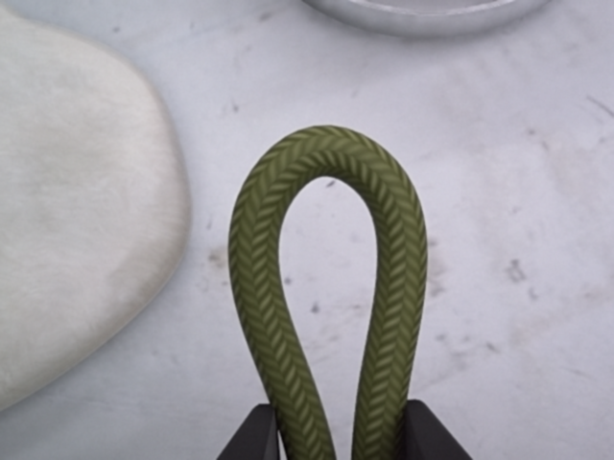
From the camera, how far is point <277, 236>? -> 3.9 inches
How far is the green loop keychain at pixel <404, 310> from me, looking through this camera? -> 3.9 inches
What depth does the camera see point <440, 457> at? -> 3.3 inches
